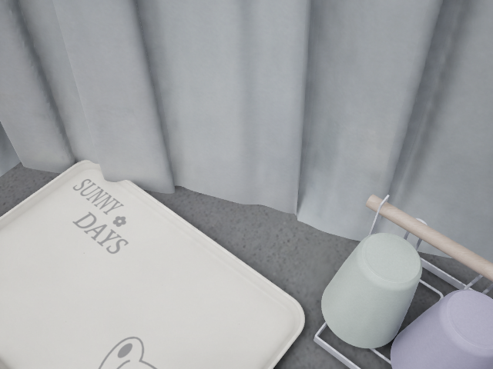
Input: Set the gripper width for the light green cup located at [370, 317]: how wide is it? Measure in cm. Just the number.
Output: 7.3
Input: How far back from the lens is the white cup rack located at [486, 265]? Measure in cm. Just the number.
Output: 41.9
